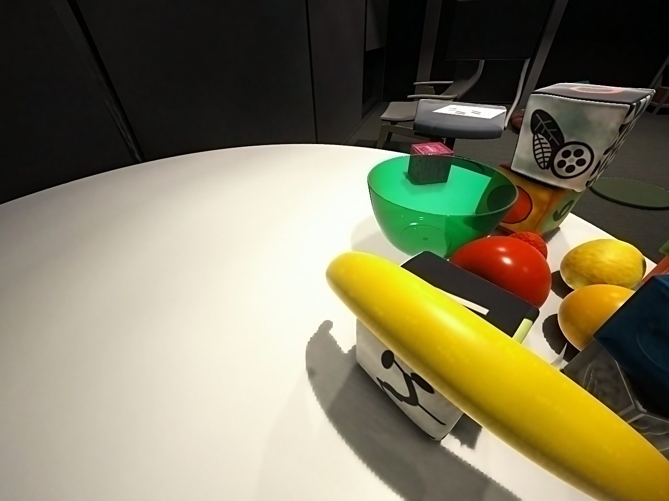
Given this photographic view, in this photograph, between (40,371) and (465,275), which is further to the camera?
(40,371)

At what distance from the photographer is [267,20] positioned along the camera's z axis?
4.262 ft

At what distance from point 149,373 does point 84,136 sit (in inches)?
31.99

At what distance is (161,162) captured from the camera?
0.60 metres

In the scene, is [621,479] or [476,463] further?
[476,463]

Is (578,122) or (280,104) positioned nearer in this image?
(578,122)

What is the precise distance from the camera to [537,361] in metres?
0.10

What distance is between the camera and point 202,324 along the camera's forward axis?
0.816 ft

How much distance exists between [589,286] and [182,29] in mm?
1247

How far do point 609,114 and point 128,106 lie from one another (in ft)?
3.39

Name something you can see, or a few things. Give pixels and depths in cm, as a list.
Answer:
- banana (611,470): 8.4 cm
- green bowl (408,189): 35.8 cm
- box (567,155): 25.2 cm
- chair (461,123): 131.7 cm

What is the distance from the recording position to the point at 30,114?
0.60 m

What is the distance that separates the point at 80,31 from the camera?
0.66 m

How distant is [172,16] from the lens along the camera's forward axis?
83.6 centimetres

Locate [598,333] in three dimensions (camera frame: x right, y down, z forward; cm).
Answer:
(16.3, 5.1, 16.1)

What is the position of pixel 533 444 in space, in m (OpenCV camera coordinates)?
(0.069, 0.067, 0.090)

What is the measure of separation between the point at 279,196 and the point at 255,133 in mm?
1095

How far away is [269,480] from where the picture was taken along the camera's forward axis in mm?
159
